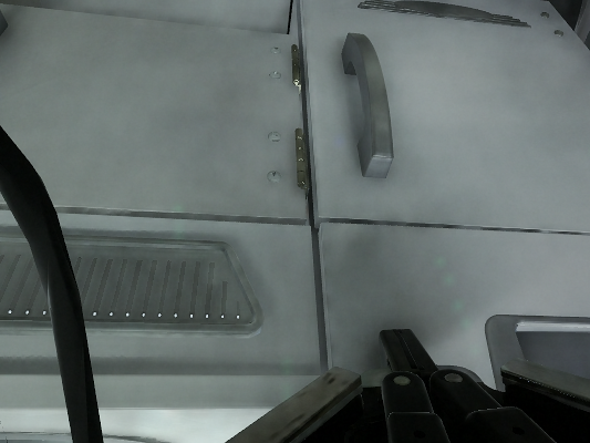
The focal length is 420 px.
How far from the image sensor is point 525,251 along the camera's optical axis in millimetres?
212

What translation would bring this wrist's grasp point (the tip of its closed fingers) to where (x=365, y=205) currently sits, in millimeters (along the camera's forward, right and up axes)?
(56, -2, 60)

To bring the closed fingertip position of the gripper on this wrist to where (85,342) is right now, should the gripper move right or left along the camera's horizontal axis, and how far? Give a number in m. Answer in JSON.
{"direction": "left", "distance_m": 0.079}

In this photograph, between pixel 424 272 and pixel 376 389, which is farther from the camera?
pixel 424 272

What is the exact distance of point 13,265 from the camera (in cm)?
17.3

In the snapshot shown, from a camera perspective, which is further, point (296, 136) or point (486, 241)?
point (296, 136)

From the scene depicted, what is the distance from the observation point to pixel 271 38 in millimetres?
315

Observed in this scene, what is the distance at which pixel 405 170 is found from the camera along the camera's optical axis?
0.784 ft

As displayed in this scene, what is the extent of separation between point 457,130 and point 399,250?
11.3cm

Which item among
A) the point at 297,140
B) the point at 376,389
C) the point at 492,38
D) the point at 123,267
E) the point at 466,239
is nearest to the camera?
the point at 376,389

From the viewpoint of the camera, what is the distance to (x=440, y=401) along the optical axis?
0.11 meters

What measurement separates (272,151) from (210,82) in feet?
0.24

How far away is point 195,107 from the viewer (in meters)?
0.25

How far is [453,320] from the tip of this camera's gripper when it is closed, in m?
0.04

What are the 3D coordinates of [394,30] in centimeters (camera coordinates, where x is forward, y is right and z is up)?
(33.8, 8.1, 15.6)

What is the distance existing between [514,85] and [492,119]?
5.3 cm

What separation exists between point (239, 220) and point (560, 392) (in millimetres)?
150

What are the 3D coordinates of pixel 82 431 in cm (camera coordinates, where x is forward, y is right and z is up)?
(8.0, -4.1, -4.1)

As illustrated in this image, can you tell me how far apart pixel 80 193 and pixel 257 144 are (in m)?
0.10

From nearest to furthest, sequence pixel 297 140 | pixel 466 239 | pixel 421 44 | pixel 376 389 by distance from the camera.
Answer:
pixel 376 389 < pixel 466 239 < pixel 297 140 < pixel 421 44

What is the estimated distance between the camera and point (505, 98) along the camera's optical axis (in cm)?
29.8

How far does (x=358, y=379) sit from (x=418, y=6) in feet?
1.17

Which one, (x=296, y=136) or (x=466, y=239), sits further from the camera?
(x=296, y=136)

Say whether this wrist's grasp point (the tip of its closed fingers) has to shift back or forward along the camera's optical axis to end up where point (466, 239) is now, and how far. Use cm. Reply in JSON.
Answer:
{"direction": "forward", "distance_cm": 4.9}

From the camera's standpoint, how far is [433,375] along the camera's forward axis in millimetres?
119

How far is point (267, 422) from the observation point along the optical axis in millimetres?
95

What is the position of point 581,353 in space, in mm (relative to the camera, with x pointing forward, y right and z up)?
(188, 130, -60)
